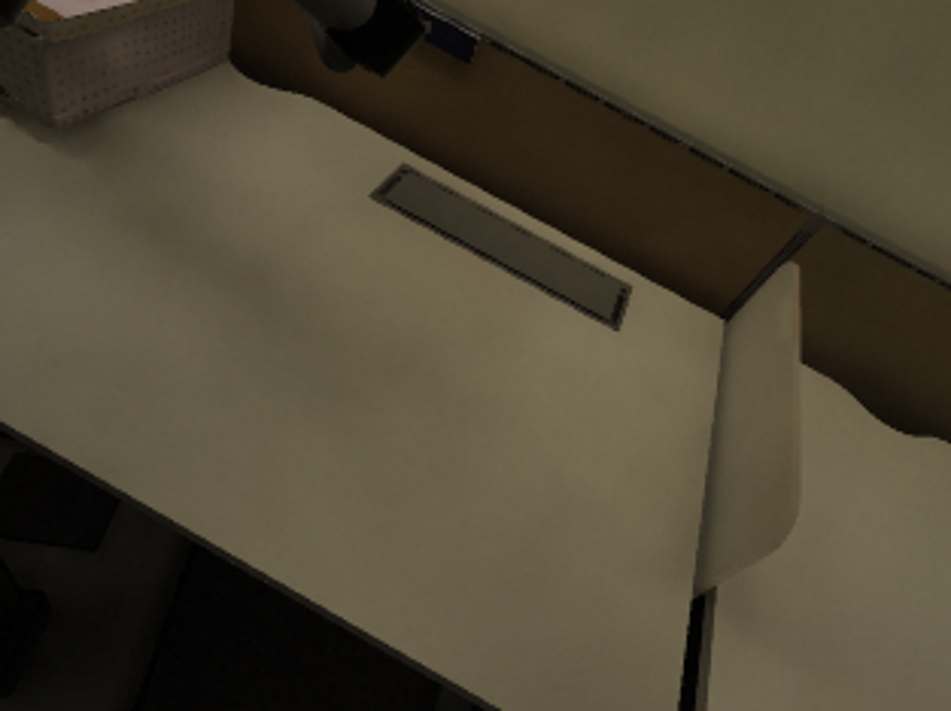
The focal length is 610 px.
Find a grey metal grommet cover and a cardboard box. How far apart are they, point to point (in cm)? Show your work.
Grey metal grommet cover: at (439, 211), depth ≈ 111.0 cm
Cardboard box: at (135, 56), depth ≈ 97.5 cm
Difference in the image plane ≈ 52.7 cm
Depth difference = 111.0 − 97.5 = 13.5 cm
Straight-line distance = √(difference in the image plane² + depth difference²) = √(52.7² + 13.5²) = 54.4 cm
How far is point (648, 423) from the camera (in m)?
0.94
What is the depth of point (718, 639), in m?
0.74
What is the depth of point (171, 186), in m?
0.93
